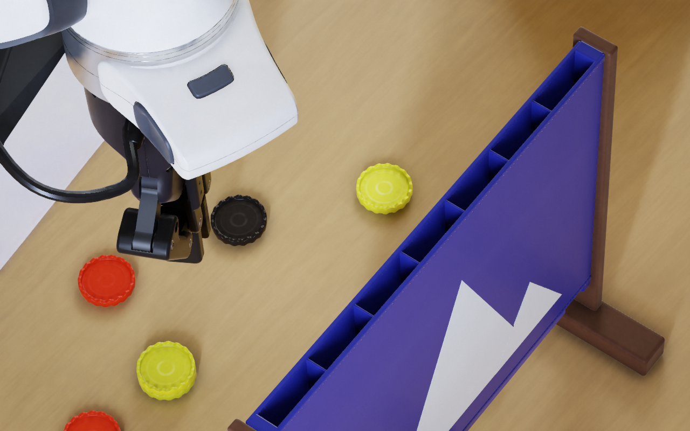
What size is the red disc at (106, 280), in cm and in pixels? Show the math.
Actual size ≈ 3.2 cm
Edges: (78, 285), (135, 275)
Size in pixels = √((135 - 78)² + (285 - 275)²) = 58 px
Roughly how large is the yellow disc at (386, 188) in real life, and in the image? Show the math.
Actual size ≈ 3.2 cm
Edges: (356, 188), (412, 188)
Size in pixels = 412 - 356 = 56 px
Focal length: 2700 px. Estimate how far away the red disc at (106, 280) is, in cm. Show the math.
Distance = focal length × actual size / size in pixels = 2700 × 3.2 / 58 = 149.0 cm
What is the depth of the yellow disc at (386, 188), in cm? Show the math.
Distance = focal length × actual size / size in pixels = 2700 × 3.2 / 56 = 154.3 cm
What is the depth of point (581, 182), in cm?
134.7
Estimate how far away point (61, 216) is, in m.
1.538
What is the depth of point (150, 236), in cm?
135.0
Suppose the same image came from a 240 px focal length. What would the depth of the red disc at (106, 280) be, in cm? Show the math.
Distance = focal length × actual size / size in pixels = 240 × 3.2 / 58 = 13.2 cm
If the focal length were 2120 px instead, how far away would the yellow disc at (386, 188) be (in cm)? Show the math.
Distance = focal length × actual size / size in pixels = 2120 × 3.2 / 56 = 121.1 cm
